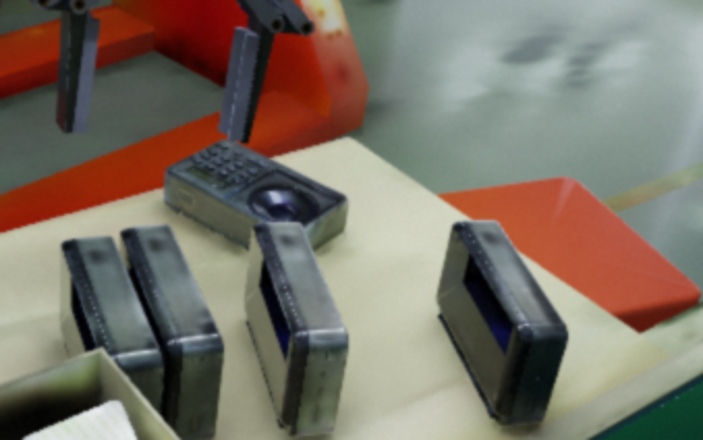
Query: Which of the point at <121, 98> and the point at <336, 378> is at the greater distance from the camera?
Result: The point at <121, 98>.
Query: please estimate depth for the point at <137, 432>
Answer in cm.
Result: 52.3 cm.
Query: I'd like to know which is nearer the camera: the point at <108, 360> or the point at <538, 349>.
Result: The point at <108, 360>.
